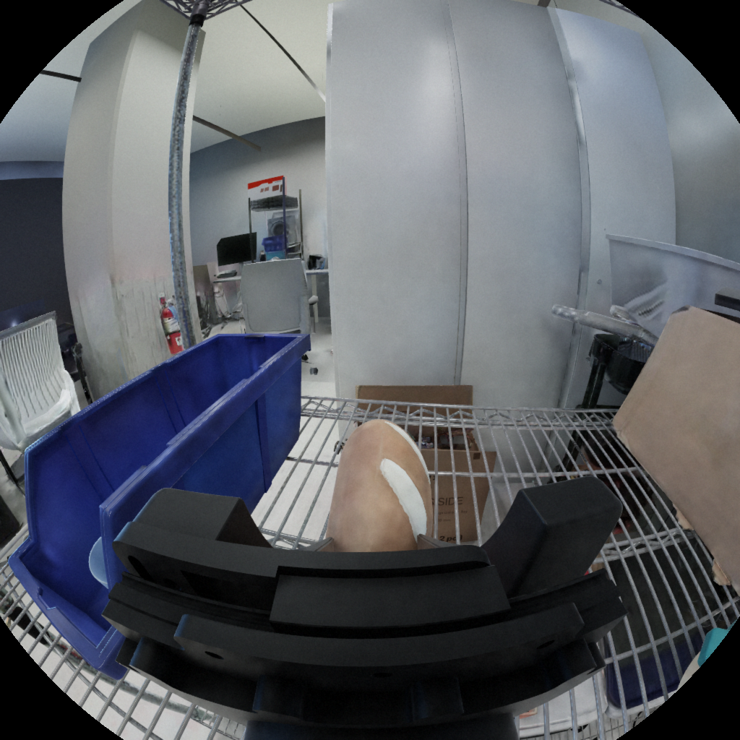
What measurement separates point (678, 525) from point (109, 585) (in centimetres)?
47.2

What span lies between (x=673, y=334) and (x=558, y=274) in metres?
0.70

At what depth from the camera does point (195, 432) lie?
6.30 inches

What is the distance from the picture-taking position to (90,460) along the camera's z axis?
0.566 feet

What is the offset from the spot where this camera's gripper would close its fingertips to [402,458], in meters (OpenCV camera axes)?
(0.016, -0.040, 0.023)

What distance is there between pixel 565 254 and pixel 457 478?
2.744 feet

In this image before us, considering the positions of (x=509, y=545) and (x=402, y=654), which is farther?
(x=509, y=545)

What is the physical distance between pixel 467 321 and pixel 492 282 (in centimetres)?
16.0

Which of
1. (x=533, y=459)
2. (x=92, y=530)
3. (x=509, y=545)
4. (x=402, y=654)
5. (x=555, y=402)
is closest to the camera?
(x=402, y=654)

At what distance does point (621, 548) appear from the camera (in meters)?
0.45

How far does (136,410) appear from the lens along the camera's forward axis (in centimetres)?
23.2

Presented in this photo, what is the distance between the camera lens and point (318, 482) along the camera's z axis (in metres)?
1.30

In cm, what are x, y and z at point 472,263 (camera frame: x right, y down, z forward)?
(34.2, -35.4, 93.6)

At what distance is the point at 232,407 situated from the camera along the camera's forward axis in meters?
0.20

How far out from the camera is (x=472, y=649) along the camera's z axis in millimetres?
21

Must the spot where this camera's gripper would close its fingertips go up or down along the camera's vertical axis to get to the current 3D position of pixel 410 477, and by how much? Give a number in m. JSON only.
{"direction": "up", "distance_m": 0.031}

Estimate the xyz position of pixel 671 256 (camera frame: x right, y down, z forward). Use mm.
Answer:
(655, -246, 400)

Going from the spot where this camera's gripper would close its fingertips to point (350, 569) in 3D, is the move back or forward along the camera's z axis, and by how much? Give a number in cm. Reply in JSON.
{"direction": "back", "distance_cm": 10.8}

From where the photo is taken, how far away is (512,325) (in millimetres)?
985

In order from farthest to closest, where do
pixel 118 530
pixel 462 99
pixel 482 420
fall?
1. pixel 462 99
2. pixel 482 420
3. pixel 118 530

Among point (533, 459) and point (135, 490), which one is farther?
point (533, 459)

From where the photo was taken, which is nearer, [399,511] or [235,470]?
[399,511]

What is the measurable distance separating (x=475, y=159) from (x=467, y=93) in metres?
0.27

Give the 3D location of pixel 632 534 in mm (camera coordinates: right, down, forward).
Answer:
(1080, 676, 798)

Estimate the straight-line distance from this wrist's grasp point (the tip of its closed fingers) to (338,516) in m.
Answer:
0.02

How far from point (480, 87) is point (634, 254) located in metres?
0.75

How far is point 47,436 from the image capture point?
133 millimetres
